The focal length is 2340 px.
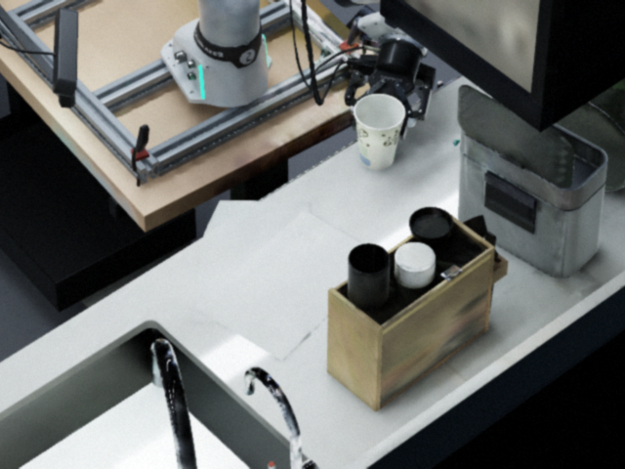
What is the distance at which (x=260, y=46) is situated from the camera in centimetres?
430.0

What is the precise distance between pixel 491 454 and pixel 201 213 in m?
1.579

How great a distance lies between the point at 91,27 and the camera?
4559mm

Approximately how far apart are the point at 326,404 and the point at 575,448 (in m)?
0.521

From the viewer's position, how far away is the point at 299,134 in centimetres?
437.4

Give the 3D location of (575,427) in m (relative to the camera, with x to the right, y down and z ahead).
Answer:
(0.446, 0.327, 3.975)

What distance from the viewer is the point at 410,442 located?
3.577 metres

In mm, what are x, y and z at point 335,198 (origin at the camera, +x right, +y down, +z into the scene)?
(40, -62, 4062)

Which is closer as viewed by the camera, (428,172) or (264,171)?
(428,172)

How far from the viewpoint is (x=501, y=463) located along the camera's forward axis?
3.853 metres

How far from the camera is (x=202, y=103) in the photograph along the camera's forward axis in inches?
171.23

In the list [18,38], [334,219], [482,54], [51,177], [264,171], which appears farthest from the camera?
[51,177]

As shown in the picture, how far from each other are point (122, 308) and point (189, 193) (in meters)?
0.442

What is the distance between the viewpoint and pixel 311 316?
3873mm

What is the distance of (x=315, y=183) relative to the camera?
4.088 metres

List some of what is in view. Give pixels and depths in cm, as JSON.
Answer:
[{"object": "black canister", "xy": [373, 261], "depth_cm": 363.3}, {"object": "white sheet", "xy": [292, 270], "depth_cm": 394.3}, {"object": "wooden organizer box", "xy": [430, 314], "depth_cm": 367.9}, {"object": "paper cup", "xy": [381, 123], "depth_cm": 411.6}, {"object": "black round lid", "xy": [431, 221], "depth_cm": 375.0}]

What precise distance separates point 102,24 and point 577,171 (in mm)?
1115

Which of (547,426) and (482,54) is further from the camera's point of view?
(547,426)
